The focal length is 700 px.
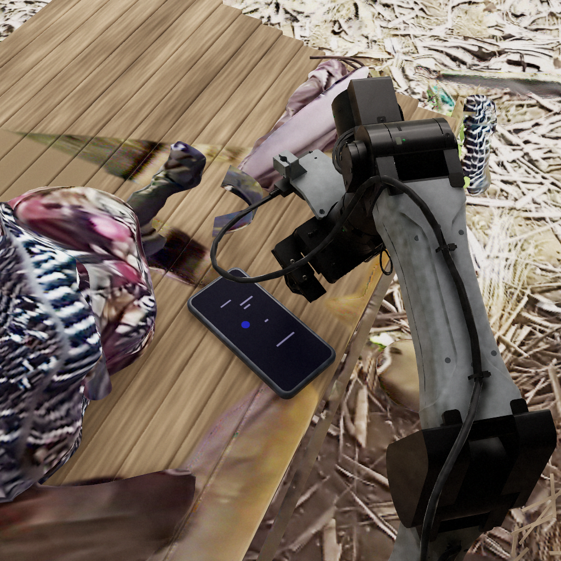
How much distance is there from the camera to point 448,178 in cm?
52.6

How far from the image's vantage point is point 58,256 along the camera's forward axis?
2.255 feet

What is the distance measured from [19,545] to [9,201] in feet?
1.14

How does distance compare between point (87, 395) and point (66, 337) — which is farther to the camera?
point (87, 395)

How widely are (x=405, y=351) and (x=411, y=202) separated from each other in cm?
91.7

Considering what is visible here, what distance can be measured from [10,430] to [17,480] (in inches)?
1.96

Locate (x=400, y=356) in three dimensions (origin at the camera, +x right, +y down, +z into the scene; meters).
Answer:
(0.237, 0.152, 1.392)

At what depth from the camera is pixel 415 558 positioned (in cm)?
59.3

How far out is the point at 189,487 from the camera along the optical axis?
669mm

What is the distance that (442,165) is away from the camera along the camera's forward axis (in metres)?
0.54

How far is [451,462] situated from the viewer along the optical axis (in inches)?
17.49

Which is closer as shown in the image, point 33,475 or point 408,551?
point 408,551

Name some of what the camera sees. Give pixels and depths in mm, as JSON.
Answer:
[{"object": "dark twisted strip", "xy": [187, 166], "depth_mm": 812}, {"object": "smartphone", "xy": [238, 305], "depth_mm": 789}]

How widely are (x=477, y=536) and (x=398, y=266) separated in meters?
0.23

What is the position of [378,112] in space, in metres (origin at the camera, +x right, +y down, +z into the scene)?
(0.085, -0.146, 0.607)

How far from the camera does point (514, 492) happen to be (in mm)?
509

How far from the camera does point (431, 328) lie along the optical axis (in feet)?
1.61

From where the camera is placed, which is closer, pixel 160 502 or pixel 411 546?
pixel 411 546
